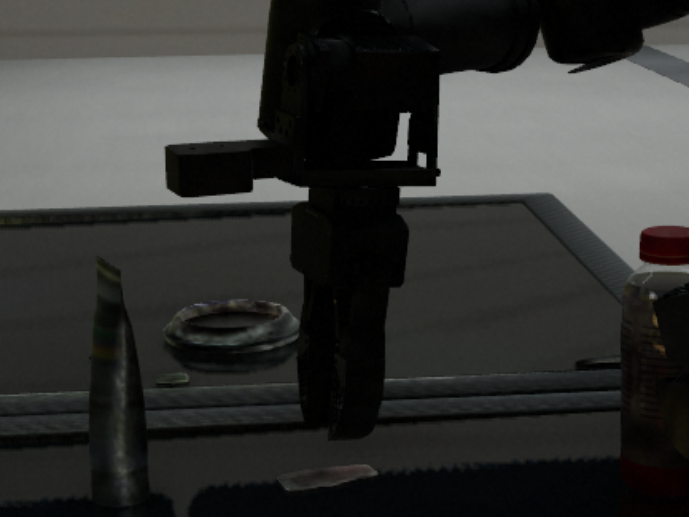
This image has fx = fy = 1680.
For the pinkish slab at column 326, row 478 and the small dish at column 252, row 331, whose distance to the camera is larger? Probably the small dish.
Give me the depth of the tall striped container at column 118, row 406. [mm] It's about 1092 millimetres away.
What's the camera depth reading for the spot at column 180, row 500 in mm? Roughly 1118 millimetres from the viewpoint.
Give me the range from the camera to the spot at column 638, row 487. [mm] Around 1101 millimetres.
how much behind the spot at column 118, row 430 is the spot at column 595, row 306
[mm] About 477 millimetres further away.
